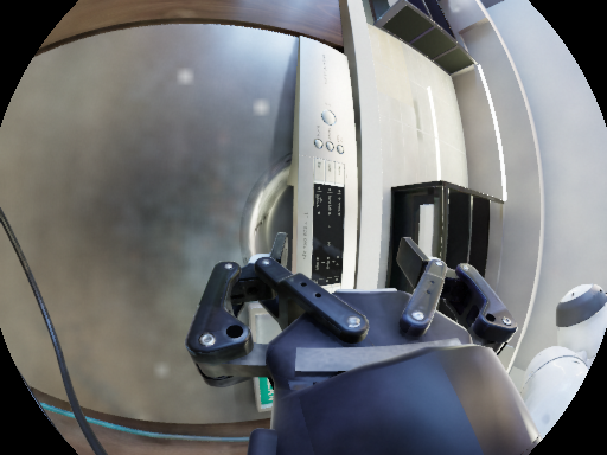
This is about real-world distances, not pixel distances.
**So how far is pixel (193, 341) from pixel (443, 187)?**
Around 97.6 centimetres.

**Compute the depth of pixel (189, 290) in camera coordinates.**
I'd say 21.2 centimetres.

**Of pixel (443, 187) and pixel (301, 345), which is a longer way from the camera?**
Pixel (443, 187) is further away.

